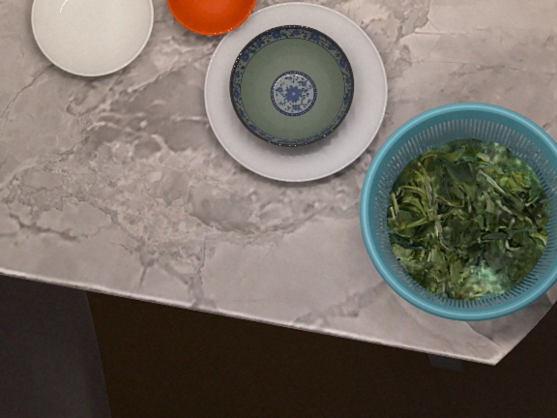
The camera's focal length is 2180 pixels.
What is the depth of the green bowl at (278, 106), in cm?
269.0
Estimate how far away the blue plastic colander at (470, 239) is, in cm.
265.0
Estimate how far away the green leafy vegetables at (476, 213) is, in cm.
272.2
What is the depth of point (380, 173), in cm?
265.0
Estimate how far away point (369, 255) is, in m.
2.620
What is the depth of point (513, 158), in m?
2.709
